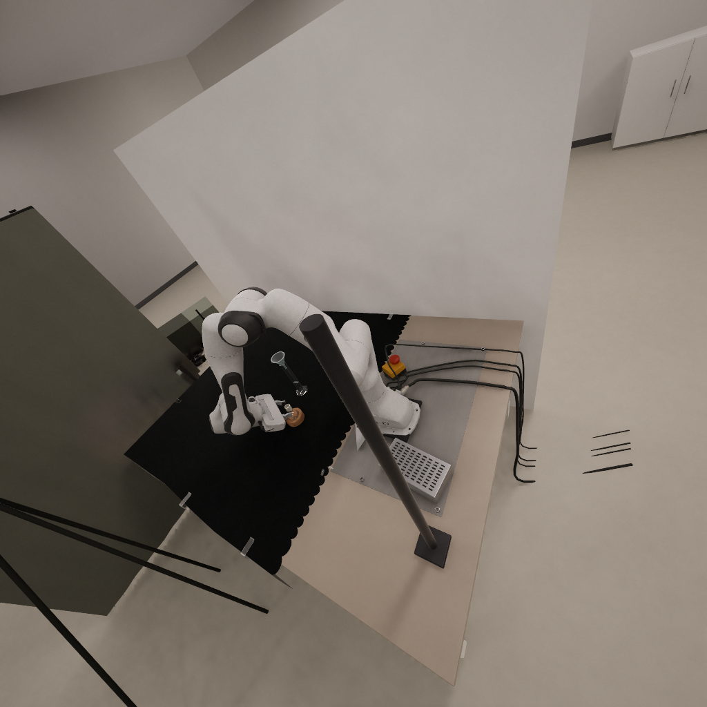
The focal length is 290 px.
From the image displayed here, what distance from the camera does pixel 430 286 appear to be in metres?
1.35

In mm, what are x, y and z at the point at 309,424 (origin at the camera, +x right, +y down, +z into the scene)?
(-185, 298, 1229)

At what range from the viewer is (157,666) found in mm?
1372

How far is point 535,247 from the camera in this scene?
1.03 meters

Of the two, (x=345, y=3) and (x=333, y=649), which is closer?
(x=345, y=3)

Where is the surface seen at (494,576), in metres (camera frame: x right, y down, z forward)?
(0.586, 0.926, 1.209)

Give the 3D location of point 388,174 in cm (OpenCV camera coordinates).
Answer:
(12.8, -65.9, 107.1)

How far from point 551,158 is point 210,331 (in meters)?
1.09

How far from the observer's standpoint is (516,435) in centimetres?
121.0

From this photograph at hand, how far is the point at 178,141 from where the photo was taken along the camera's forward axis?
1.39 meters

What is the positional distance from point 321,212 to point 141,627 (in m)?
2.28

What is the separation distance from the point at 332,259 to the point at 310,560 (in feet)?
4.15

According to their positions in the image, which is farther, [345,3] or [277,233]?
[277,233]

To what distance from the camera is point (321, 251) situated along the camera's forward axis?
1491 mm

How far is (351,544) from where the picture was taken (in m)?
0.86

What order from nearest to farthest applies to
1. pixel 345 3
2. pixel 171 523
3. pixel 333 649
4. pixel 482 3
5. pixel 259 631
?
pixel 482 3 → pixel 345 3 → pixel 333 649 → pixel 259 631 → pixel 171 523

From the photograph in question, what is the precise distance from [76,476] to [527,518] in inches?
84.16

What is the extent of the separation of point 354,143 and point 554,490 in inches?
66.72

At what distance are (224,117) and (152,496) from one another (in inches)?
79.02

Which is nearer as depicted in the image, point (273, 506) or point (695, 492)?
point (273, 506)

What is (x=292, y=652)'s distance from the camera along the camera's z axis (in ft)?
4.10

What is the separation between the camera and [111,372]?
1.49 m

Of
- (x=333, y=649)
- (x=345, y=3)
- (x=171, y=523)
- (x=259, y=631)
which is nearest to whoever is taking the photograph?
(x=345, y=3)
